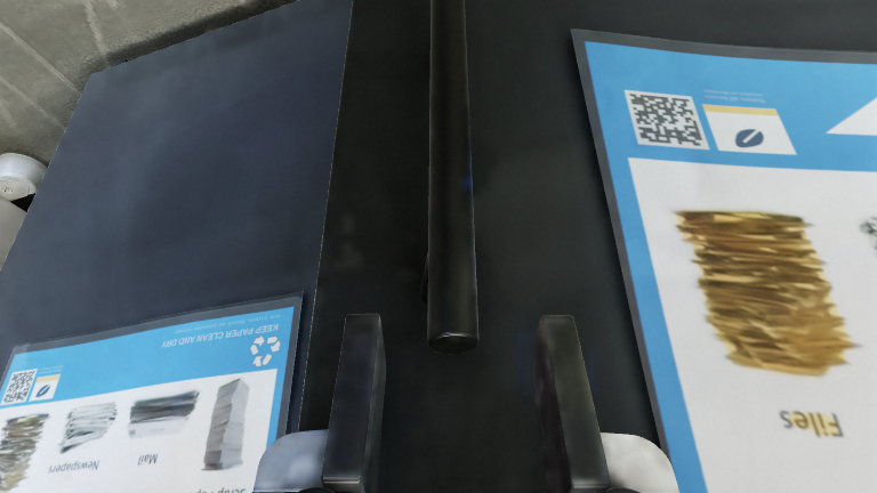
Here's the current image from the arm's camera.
Looking at the image, is pixel (815, 104) situated on the gripper's left or right?
The lateral correction needed for pixel (815, 104) is to the right.
How far forward, along the gripper's axis, is pixel (697, 186) from the tips of the jaws? I need it in meters.
Moving straight along its axis, the tool tip reaches the level of pixel (697, 186) after 0.082 meters.
Left or right: where is pixel (537, 267) relative to the jaws?
Pixel (537, 267) is positioned to the gripper's right.
